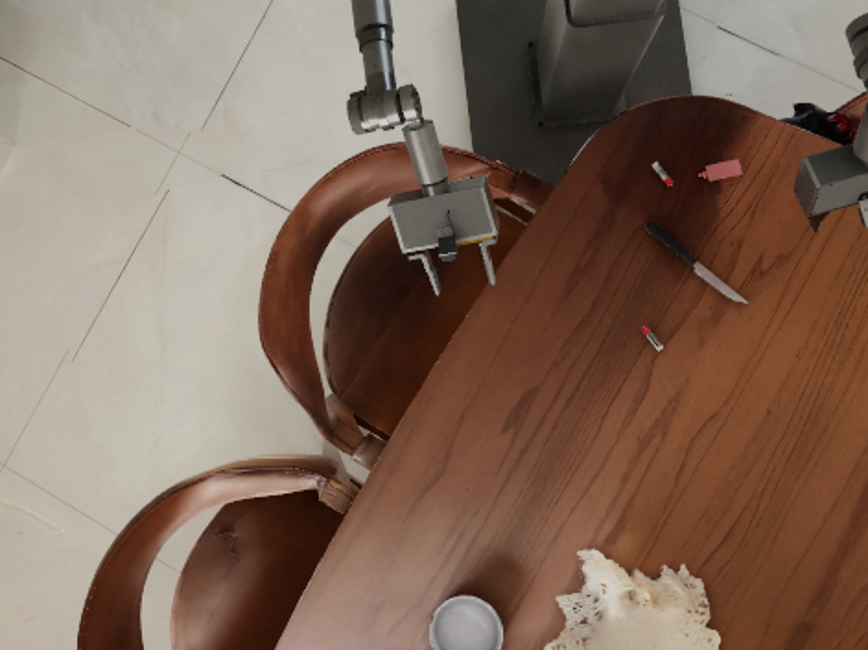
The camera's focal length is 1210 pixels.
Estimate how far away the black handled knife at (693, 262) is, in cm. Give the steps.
True size ≈ 18.3 cm
Edge pixels: (647, 223), (738, 301)
Size in pixels = √((738 - 647)² + (301 - 223)²) = 120 px
Distance = focal length · true size / size in pixels = 1210 · 18.3 / 120 = 184.5 cm
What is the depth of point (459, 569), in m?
1.874
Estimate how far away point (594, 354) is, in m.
1.894
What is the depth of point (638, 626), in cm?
178.7
